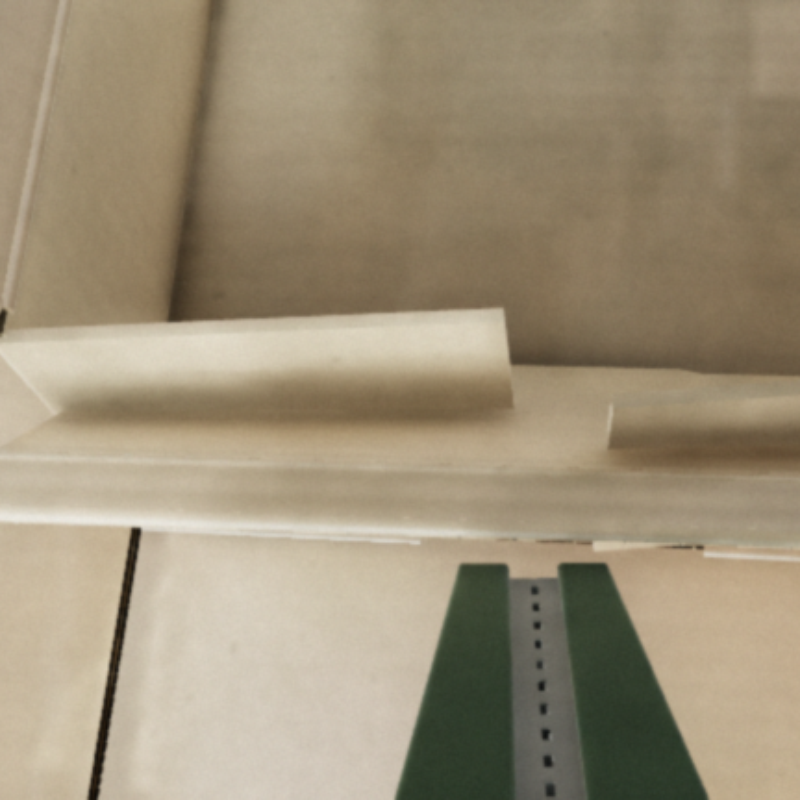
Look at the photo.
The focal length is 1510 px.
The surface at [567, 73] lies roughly 11 cm from the fingertips.
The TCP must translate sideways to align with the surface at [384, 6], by 2 cm to the left.
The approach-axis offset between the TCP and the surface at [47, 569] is 6 cm.
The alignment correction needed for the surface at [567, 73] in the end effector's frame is 1 cm to the right and 6 cm up.
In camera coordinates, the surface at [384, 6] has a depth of 23 cm.
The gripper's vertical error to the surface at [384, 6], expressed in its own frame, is 6 cm up.
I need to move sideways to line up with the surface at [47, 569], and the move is 6 cm to the left.
